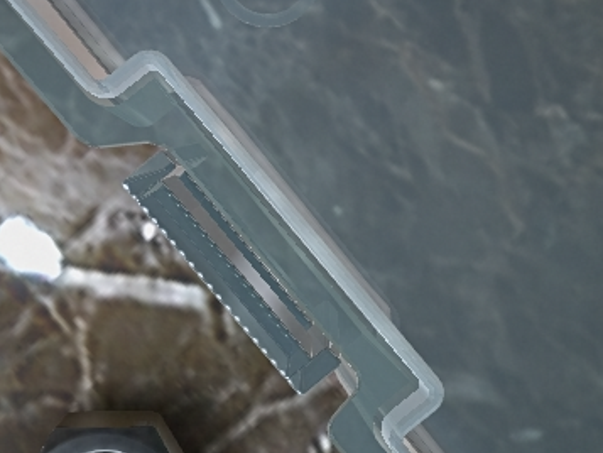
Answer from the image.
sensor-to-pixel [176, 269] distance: 5.9 in.
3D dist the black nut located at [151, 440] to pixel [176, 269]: 0.9 in.
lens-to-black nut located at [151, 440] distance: 5.5 in.
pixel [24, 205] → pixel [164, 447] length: 1.4 in.
